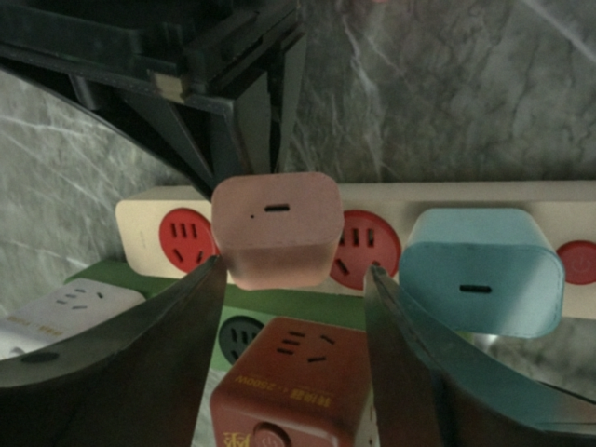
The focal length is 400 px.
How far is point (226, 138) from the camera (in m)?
0.14
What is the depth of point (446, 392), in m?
0.07
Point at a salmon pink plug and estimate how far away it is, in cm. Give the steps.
Location: (285, 221)
Opposite edges: (212, 234), (342, 227)
Size in pixels = sqrt((342 - 212)**2 + (234 - 227)**2) = 130 px
Real size ~ 4.1 cm
Depth = focal length * real size / size in pixels = 400 * 4.1 / 130 = 12.6 cm
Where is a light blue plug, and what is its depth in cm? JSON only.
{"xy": [465, 285], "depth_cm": 11.4}
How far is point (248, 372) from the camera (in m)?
0.15
